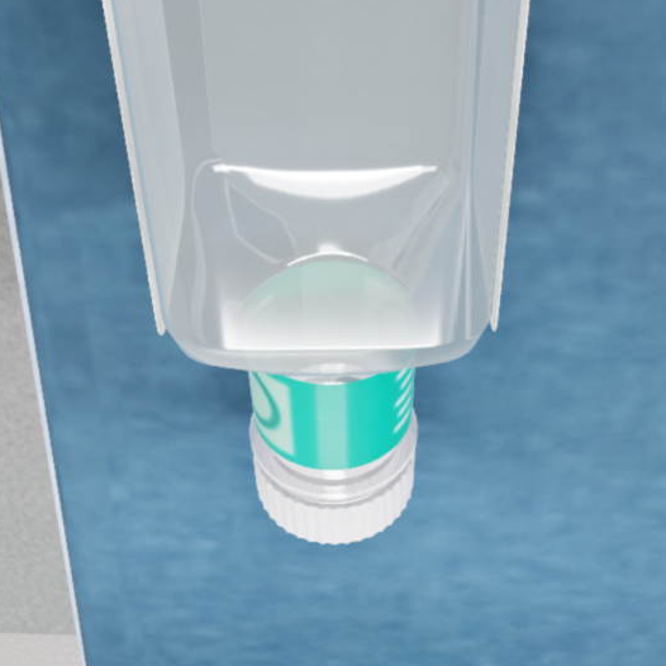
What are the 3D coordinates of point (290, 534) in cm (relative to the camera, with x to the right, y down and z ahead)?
(-1.2, 5.8, 34.5)

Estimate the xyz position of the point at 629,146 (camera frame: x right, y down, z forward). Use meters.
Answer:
(0.063, -0.040, 0.246)

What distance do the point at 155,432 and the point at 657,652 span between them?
0.188 metres

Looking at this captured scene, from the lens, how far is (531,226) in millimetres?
262

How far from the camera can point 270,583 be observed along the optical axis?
362 millimetres

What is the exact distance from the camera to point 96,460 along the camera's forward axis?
1.052ft

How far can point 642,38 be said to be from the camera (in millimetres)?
227

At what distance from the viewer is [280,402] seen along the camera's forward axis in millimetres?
236

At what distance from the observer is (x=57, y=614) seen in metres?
1.769

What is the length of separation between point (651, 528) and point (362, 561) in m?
0.084

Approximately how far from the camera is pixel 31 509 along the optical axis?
1588 mm

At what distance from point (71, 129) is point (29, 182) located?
0.71 inches

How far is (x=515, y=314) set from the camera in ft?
0.923
